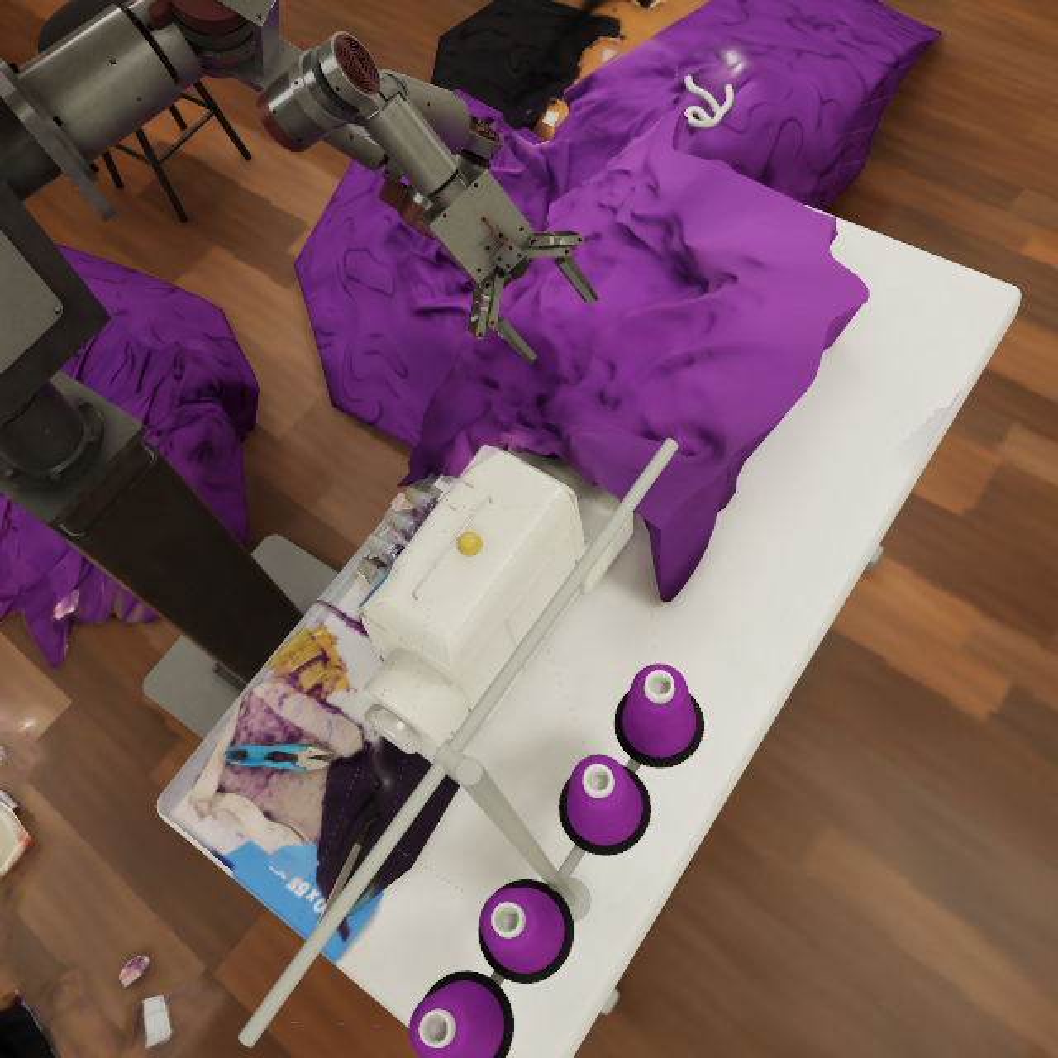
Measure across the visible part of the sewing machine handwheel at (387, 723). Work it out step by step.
Physical size ≈ 6.4 cm
Endpoints: (368, 709), (418, 746)
Apparent size = √((418 − 368)² + (746 − 709)²) = 62 px
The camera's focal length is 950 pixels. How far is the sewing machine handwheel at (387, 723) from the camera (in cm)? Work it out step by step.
Depth = focal length × physical size / apparent size = 950 × 6.4 / 62 = 98.1 cm
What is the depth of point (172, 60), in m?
0.969
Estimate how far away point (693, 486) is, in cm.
107.4
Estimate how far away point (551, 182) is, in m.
2.018
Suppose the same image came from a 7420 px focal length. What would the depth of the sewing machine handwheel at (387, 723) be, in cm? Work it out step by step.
Depth = focal length × physical size / apparent size = 7420 × 6.4 / 62 = 765.9 cm
